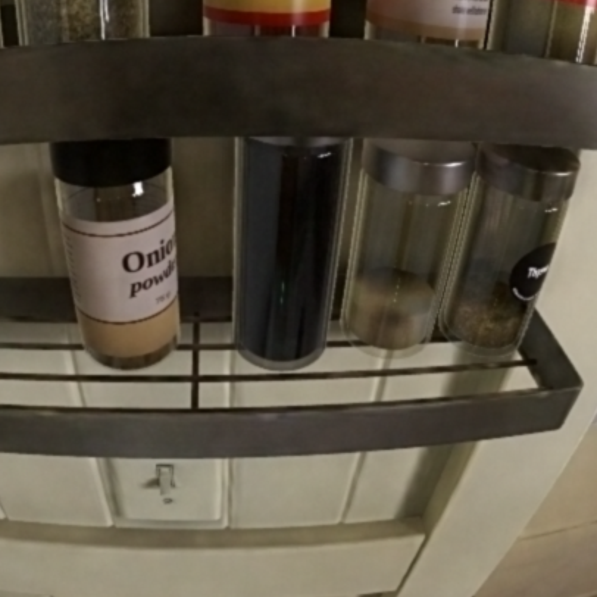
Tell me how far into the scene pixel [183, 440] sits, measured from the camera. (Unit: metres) about 0.199 metres
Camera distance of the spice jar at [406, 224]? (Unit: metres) about 0.205 metres
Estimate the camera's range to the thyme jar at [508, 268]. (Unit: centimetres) about 22.1 centimetres
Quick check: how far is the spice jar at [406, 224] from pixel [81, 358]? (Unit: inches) about 7.1 inches
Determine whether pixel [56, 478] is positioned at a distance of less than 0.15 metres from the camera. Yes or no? no
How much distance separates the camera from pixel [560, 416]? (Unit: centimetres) about 22.2 centimetres
